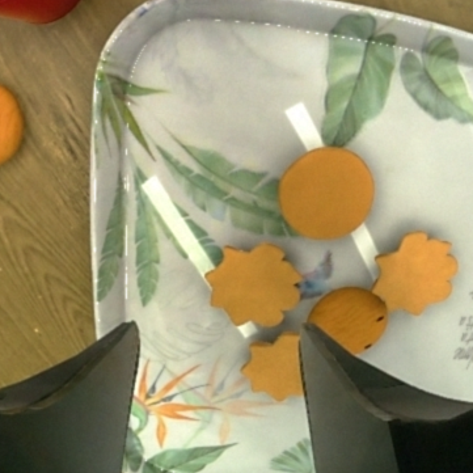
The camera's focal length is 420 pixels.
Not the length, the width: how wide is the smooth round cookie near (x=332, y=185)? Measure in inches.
1.7
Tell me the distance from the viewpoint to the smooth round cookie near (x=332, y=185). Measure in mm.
180
